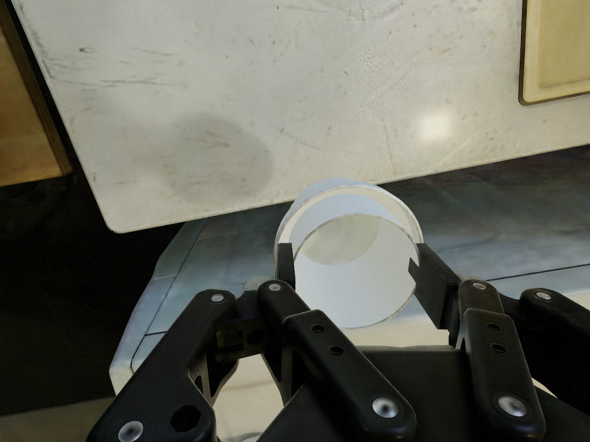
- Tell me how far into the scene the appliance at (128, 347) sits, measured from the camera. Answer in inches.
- 12.8in.
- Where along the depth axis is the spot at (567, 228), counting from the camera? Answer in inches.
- 15.3in.
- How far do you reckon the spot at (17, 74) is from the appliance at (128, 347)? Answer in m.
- 0.362m.
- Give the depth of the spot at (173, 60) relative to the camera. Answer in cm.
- 29.4cm.
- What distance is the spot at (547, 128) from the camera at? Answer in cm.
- 32.6cm.
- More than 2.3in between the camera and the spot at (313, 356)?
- Yes.
